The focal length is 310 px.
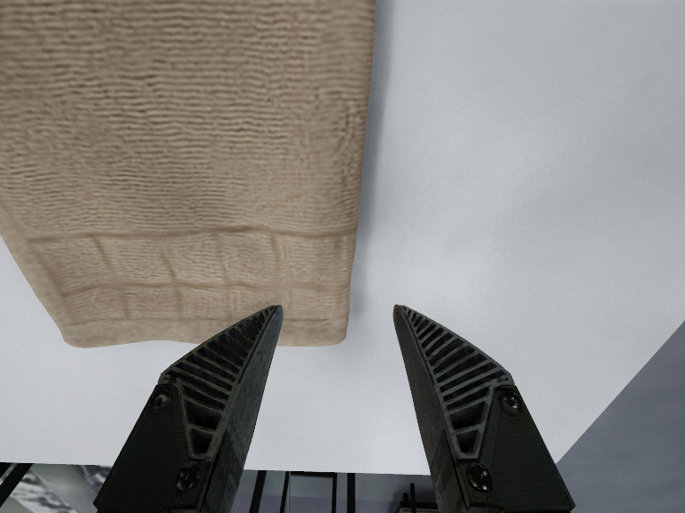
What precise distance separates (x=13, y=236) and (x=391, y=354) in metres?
0.204

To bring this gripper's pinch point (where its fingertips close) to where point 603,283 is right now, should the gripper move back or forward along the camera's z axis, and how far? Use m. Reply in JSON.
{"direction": "forward", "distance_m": 0.023}

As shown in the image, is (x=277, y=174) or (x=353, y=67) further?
(x=277, y=174)

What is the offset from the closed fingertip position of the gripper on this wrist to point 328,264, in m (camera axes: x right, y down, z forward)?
(-0.005, -0.019, 0.001)

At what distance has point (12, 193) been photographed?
0.128 metres

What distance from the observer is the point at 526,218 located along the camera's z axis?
0.488 feet

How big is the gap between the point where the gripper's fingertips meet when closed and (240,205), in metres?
0.063

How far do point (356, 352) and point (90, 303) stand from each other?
151 millimetres

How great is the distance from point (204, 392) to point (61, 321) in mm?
124

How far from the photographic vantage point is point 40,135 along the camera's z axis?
116 mm

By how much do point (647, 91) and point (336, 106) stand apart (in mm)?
120

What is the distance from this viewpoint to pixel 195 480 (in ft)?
0.244

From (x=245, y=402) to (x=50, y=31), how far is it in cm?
13.4

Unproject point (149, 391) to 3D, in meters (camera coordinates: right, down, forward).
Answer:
(-0.143, 0.100, 0.230)

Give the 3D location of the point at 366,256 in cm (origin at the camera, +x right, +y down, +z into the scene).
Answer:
(1.2, 0.0, 16.2)

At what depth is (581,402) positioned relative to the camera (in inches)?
9.09

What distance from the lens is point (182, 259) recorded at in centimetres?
15.5

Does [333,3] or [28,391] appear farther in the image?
[28,391]

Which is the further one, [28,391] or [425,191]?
[28,391]

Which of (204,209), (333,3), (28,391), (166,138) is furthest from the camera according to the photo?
(28,391)

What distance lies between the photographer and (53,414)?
249 mm

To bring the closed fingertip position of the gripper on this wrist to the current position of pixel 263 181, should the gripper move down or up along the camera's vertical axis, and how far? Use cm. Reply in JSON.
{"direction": "up", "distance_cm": 5.4}

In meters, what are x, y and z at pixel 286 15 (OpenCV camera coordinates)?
(-0.018, -0.077, 0.099)

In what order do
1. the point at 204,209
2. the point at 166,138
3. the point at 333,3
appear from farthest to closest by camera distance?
1. the point at 204,209
2. the point at 166,138
3. the point at 333,3

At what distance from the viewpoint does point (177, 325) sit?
0.169 metres

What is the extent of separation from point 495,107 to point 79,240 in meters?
0.192

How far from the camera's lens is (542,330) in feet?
0.625
